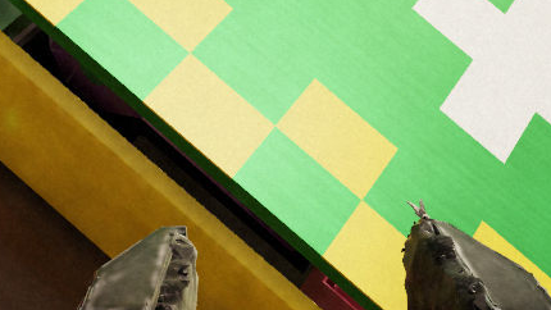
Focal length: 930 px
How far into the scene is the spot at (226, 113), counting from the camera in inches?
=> The camera is 6.4 inches from the spot at (226, 113).
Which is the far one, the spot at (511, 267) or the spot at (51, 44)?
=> It's the spot at (51, 44).
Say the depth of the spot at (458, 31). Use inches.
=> Roughly 7.6 inches.
